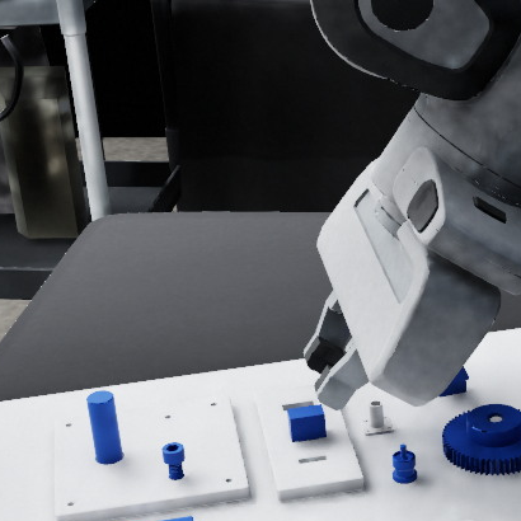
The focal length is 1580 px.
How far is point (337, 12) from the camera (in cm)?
81.4
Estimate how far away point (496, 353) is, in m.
1.039
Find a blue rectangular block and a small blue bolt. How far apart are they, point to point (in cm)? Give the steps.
Blue rectangular block: at (304, 421), depth ≈ 93.6 cm
Small blue bolt: at (175, 451), depth ≈ 90.5 cm
Gap in the image plane ≈ 7.4 cm
Depth gap = 93.6 - 90.5 = 3.1 cm
Straight-line distance = √(gap in the image plane² + depth gap²) = √(7.4² + 3.1²) = 8.0 cm
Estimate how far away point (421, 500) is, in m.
0.891
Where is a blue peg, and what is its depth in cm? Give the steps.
Position in the image: (106, 426)
Edge pixels: (99, 391), (110, 463)
Size in pixels = √((110 - 99)² + (463 - 391)²) = 73 px
True size ≈ 4.4 cm
Distance = focal length · true size / size in pixels = 1580 · 4.4 / 73 = 95.2 cm
